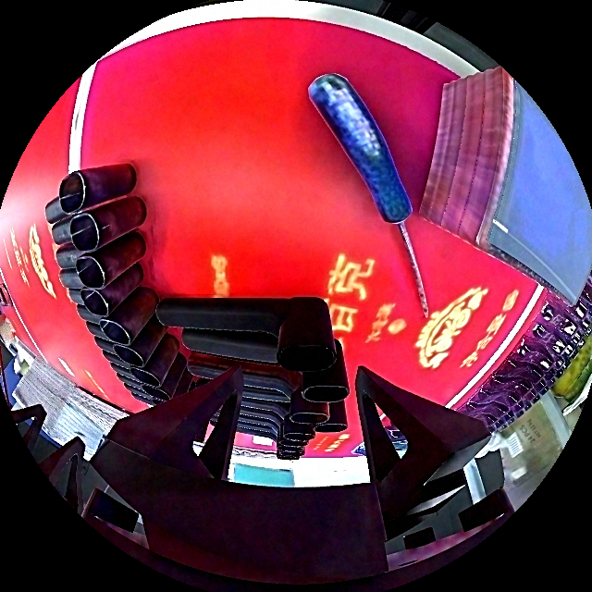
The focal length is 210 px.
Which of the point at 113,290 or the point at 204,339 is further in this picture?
the point at 204,339

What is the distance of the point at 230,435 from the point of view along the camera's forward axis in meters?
0.08

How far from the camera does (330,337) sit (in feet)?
0.38

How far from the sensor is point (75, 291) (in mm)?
131

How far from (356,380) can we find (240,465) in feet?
1.43

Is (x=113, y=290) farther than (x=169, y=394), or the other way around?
(x=169, y=394)

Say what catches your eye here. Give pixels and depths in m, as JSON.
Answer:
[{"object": "blue-topped rectangular block", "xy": [518, 210], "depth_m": 0.051}]

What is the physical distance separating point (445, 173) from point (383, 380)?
0.369 ft

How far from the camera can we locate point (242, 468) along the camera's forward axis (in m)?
0.35

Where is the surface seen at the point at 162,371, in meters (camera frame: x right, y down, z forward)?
(-0.111, 0.062, 0.144)

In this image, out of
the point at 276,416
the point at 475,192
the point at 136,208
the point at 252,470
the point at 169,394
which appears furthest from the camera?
the point at 252,470

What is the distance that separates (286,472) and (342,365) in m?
0.41

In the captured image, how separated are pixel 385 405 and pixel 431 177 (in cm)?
12.5

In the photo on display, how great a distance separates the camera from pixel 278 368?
0.18 metres

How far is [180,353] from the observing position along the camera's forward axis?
0.19 meters

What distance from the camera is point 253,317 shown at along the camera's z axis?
0.451 ft

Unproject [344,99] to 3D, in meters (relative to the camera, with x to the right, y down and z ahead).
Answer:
(0.022, -0.088, 0.064)

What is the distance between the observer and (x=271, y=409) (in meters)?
0.21
